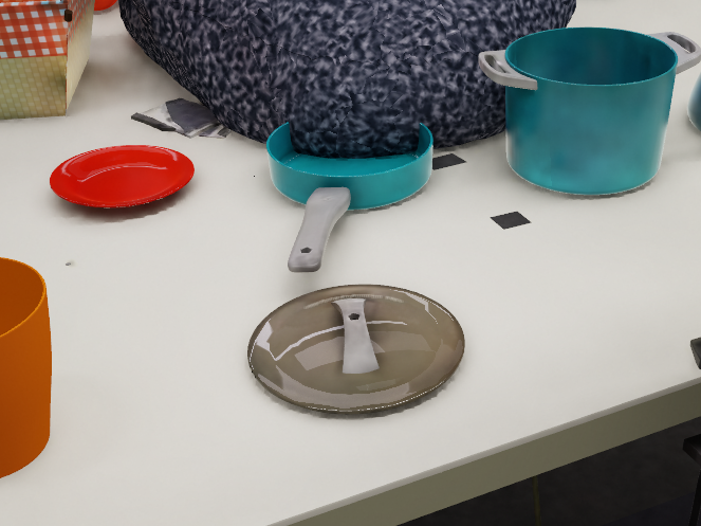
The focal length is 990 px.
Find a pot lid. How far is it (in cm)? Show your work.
Position in the image: (364, 368)
Endpoints: (247, 355), (465, 343)
Size in pixels = sqrt((465 - 247)^2 + (355 - 343)^2) = 218 px
Real size ≈ 11.2 cm
Depth = focal length * real size / size in pixels = 990 * 11.2 / 218 = 50.9 cm
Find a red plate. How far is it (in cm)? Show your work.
Position in the image: (126, 169)
Endpoints: (50, 176), (193, 176)
Size in pixels = 193 - 50 = 143 px
Real size ≈ 9.6 cm
Depth = focal length * real size / size in pixels = 990 * 9.6 / 143 = 66.5 cm
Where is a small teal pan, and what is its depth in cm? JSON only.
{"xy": [320, 176], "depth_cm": 63.3}
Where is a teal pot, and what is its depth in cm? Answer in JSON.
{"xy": [591, 126], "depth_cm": 62.7}
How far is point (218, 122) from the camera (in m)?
0.77
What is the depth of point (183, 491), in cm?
43.3
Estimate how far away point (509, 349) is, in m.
0.52
